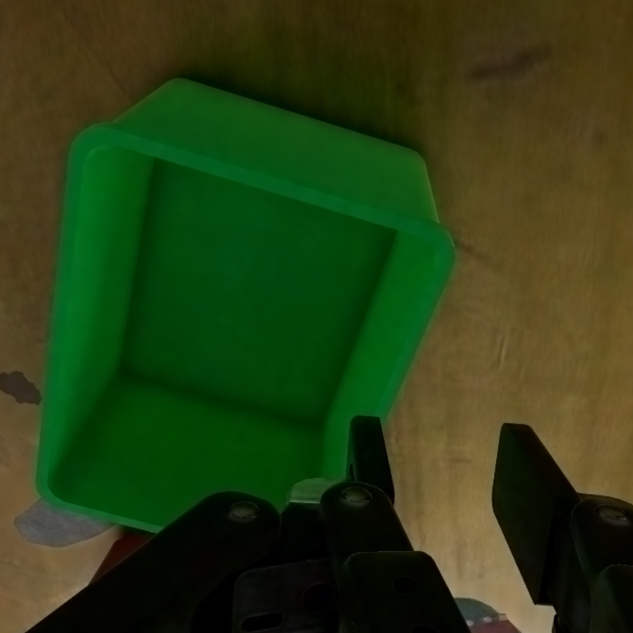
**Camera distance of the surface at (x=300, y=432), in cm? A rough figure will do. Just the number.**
31

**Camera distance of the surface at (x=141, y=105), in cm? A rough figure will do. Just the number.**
21

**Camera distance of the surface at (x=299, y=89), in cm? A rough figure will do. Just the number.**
24

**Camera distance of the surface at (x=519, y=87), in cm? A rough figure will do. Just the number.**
23

